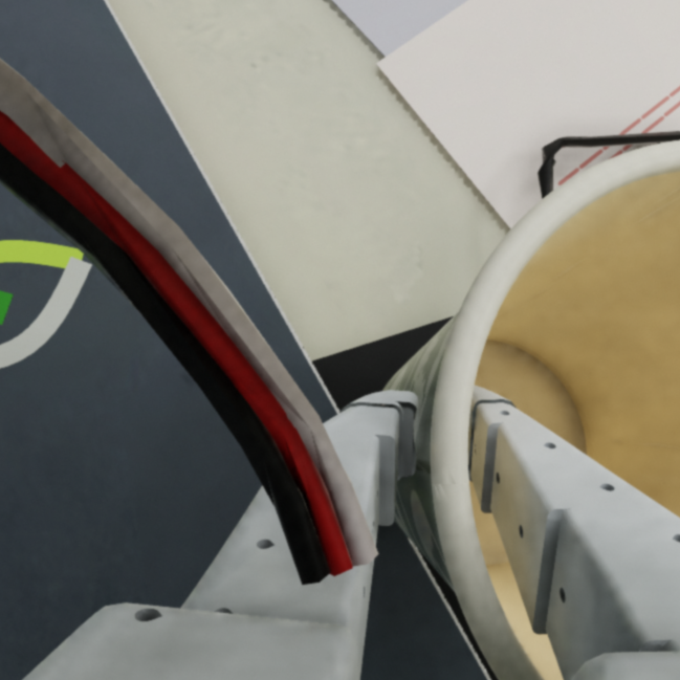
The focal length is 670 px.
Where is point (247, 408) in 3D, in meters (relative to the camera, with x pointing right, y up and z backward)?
(-0.004, -0.003, -0.031)

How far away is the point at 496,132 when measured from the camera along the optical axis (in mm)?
235

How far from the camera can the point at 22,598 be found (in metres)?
0.192

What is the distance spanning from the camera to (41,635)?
192 millimetres

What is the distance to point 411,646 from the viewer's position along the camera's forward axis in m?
0.207

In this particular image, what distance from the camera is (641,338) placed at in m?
0.143

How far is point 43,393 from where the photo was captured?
20.1cm

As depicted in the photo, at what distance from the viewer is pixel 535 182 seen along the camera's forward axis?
23.5 centimetres

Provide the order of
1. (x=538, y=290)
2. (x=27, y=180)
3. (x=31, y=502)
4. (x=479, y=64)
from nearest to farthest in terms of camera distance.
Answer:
(x=27, y=180) → (x=538, y=290) → (x=31, y=502) → (x=479, y=64)

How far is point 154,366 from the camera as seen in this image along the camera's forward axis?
0.678ft

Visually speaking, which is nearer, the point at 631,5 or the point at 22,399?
the point at 22,399

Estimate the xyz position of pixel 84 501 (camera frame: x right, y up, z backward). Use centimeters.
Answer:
(-7.6, -4.8, -19.8)

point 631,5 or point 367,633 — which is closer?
point 367,633

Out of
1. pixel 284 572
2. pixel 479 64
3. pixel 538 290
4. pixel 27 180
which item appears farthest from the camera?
pixel 479 64

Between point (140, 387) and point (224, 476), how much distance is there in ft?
0.123

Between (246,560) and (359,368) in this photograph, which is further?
(359,368)

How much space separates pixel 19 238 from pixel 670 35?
24.2 centimetres

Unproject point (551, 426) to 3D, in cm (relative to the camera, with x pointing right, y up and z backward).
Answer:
(5.5, -2.2, -17.7)

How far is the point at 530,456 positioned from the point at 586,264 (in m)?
0.056

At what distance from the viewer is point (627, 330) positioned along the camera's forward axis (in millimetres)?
144

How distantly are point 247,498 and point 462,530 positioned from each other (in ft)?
0.464

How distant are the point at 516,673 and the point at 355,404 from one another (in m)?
0.041

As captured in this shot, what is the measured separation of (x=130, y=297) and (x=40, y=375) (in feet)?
0.636
